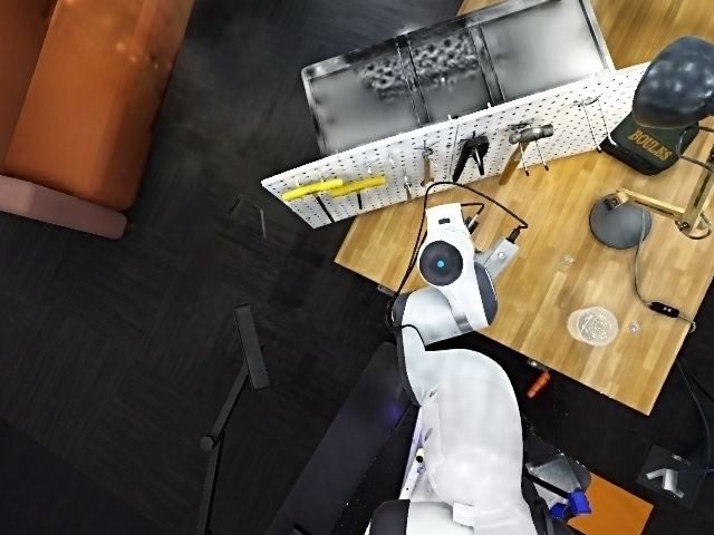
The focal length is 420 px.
nearest to cam (the hammer at 543,132|the desk lamp at 662,104)	The desk lamp.
the spot at pixel 465,310 or the dark green pliers at 483,142 nearer camera	The spot at pixel 465,310.
range to the spot at pixel 152,434	204 cm.
larger camera distance the spot at pixel 540,341 or the spot at pixel 435,338	The spot at pixel 540,341.
the spot at pixel 433,448 depth value	43 cm.
depth of the spot at pixel 616,77	78 cm.
the spot at pixel 233,263 range from camera	208 cm.
Euclidean distance the hammer at 543,132 to the desk lamp at 662,104	19 cm.
